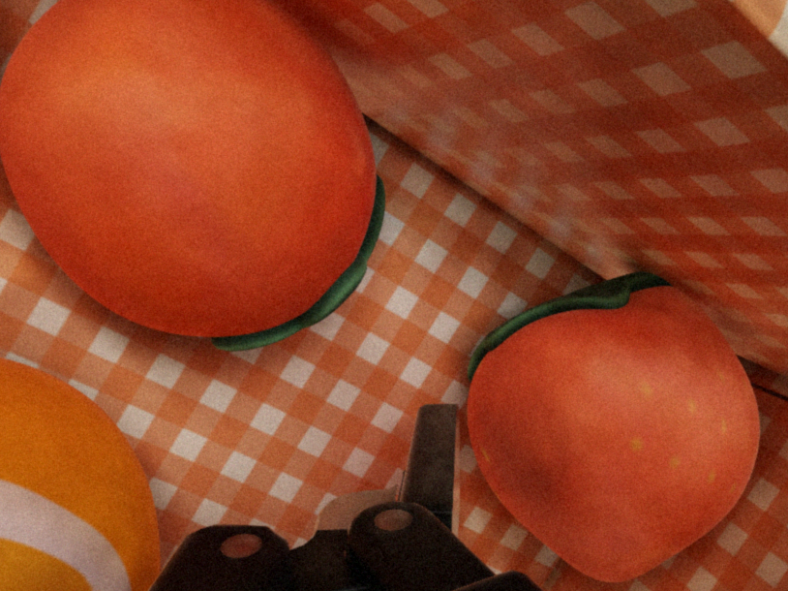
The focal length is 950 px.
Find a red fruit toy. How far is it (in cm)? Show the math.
Location: (624, 390)
Opposite edges: (536, 305), (694, 542)
Size in pixels = √((694 - 536)² + (542 - 305)²) = 285 px
Actual size ≈ 4.8 cm
Distance = focal length × actual size / size in pixels = 950 × 4.8 / 285 = 16.0 cm
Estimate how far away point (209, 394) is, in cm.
17.0
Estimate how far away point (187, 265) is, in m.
0.120
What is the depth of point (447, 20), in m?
0.113
